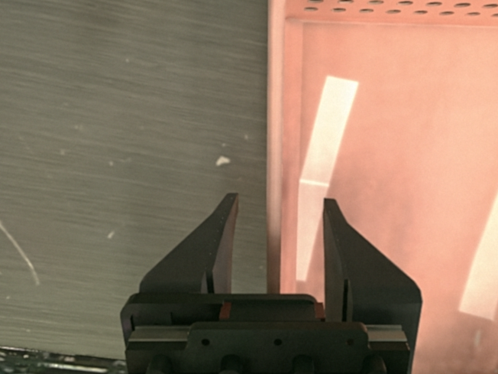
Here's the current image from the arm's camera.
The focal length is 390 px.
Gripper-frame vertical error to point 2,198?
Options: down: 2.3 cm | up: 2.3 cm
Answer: down: 2.3 cm
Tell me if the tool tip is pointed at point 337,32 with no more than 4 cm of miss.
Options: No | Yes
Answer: No
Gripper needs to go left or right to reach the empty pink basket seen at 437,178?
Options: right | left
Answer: right
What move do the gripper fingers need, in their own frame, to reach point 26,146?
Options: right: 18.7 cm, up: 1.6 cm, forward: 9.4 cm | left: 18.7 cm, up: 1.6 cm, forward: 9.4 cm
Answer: left: 18.7 cm, up: 1.6 cm, forward: 9.4 cm
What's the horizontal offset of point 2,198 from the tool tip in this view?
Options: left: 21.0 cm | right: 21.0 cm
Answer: left: 21.0 cm
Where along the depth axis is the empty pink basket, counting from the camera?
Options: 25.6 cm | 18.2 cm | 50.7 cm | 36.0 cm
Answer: 25.6 cm
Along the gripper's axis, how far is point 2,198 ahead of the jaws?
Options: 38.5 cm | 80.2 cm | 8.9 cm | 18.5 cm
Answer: 8.9 cm
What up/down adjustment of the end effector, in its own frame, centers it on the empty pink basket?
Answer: up: 0.3 cm
